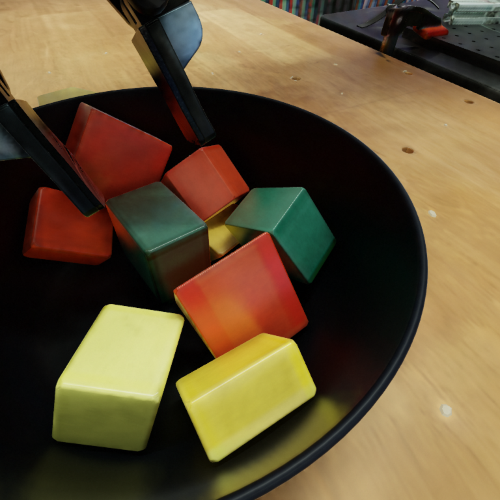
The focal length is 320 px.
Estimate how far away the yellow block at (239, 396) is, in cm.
9.0
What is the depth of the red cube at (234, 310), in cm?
12.0
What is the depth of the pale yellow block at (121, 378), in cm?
9.1
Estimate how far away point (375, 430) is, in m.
0.120
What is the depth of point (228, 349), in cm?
11.9
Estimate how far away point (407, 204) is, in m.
0.104
